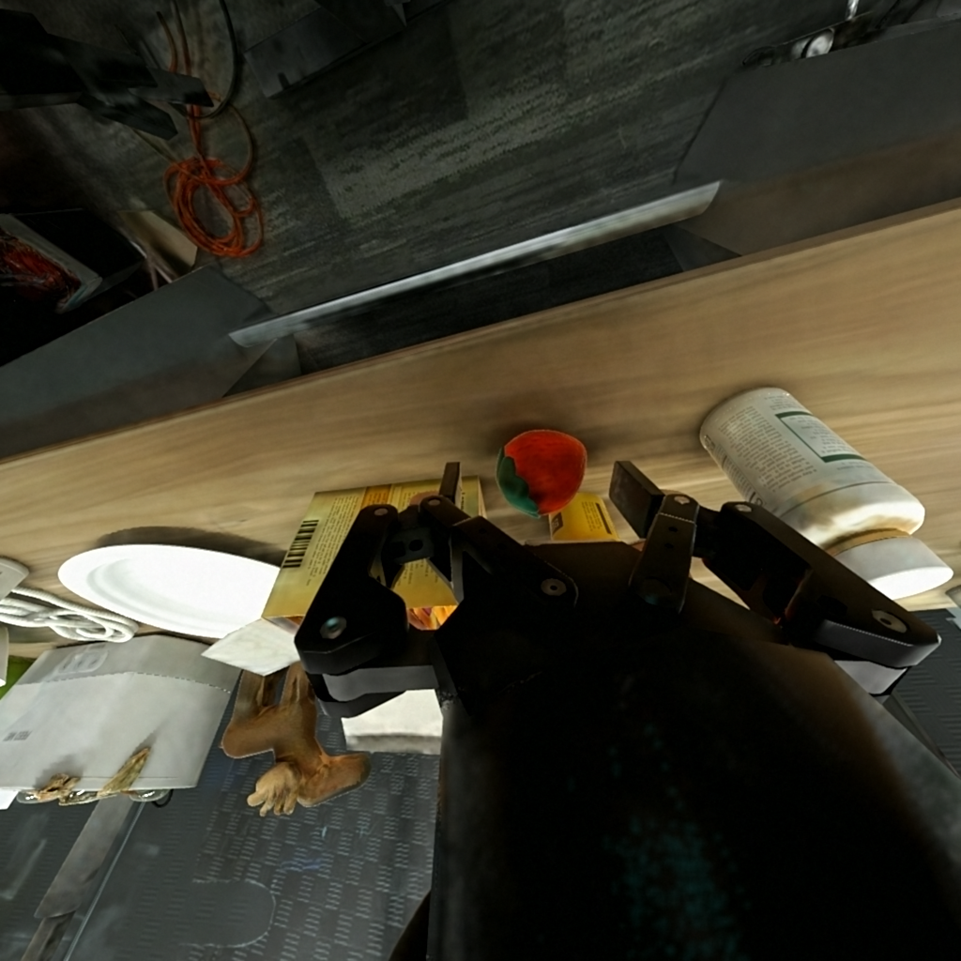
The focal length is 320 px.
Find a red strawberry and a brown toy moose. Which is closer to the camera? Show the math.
Red strawberry: at (538, 471), depth ≈ 14.7 cm
Brown toy moose: at (306, 763), depth ≈ 37.0 cm
Comparison: 14.7 < 37.0
Closer to the camera: red strawberry
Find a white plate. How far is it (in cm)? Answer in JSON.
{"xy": [150, 581], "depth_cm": 30.2}
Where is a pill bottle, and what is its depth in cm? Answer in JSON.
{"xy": [758, 460], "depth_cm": 14.0}
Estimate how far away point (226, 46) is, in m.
0.709
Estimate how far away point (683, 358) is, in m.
0.147
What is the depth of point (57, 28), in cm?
68.9
